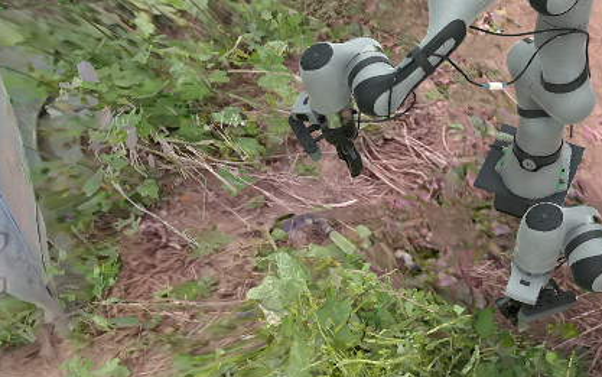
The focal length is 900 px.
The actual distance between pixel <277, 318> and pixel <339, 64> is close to 0.56m.
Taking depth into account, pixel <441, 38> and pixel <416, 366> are 0.72m apart.
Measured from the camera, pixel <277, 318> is 1.93m away.
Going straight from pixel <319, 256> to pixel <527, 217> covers 0.59m.
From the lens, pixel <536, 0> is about 1.73m away.
